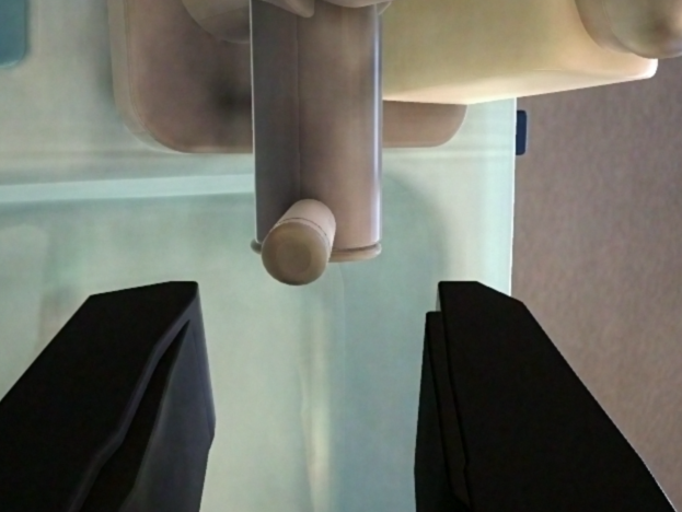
- point (157,51) vs point (148,339) closest: point (148,339)
- viewer distance to point (263,468): 9.9 inches
- distance between point (157,51) and the gray faucet knob at (297,254): 2.8 inches
